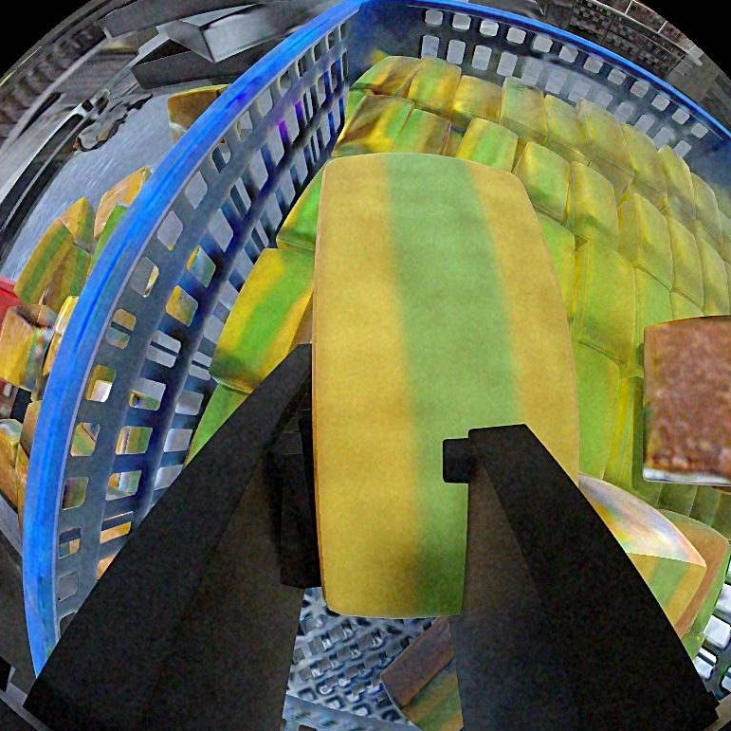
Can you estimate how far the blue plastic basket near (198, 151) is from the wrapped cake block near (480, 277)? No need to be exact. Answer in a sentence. It's about 15 cm.
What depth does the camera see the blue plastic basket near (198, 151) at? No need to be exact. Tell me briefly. 12 cm from the camera.
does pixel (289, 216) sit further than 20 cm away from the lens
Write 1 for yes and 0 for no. 0
